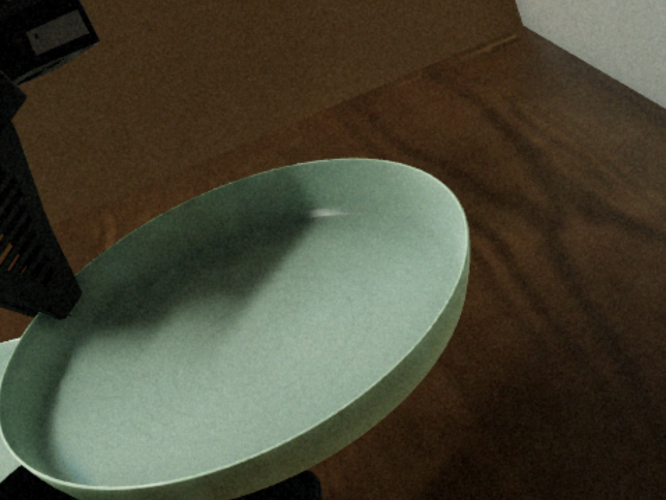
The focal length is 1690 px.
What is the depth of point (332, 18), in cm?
123.1
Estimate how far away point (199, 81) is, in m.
1.23
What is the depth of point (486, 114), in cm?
111.4
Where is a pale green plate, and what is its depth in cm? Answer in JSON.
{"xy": [176, 365], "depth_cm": 63.0}
